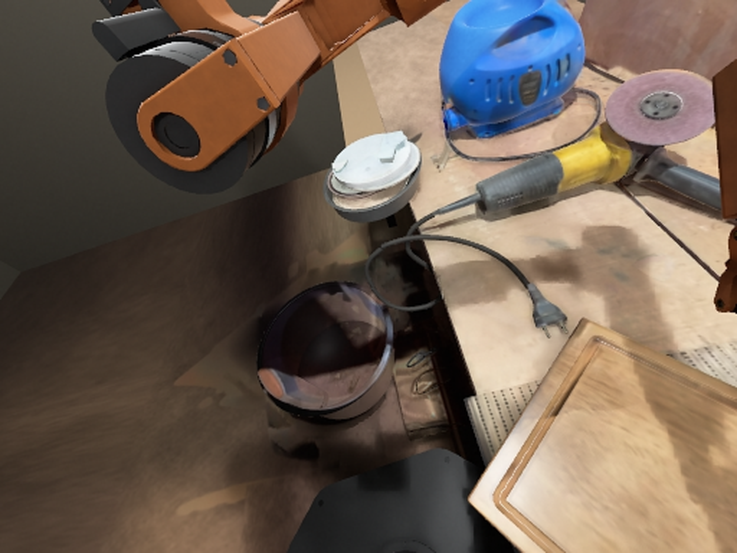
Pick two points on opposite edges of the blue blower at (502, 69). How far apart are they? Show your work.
Physical span ≈ 23.7 cm
Edges: (439, 69), (581, 69)
Span in pixels = 581 - 439 = 142 px
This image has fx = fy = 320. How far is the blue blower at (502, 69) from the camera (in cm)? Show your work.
Distance from the camera = focal length × physical span / span in pixels = 320 × 23.7 / 142 = 53.4 cm
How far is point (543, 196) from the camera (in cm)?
46.5
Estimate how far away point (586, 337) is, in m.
0.332
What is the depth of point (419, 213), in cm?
54.3
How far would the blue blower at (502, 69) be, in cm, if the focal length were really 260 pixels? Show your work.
Distance from the camera = focal length × physical span / span in pixels = 260 × 23.7 / 142 = 43.4 cm
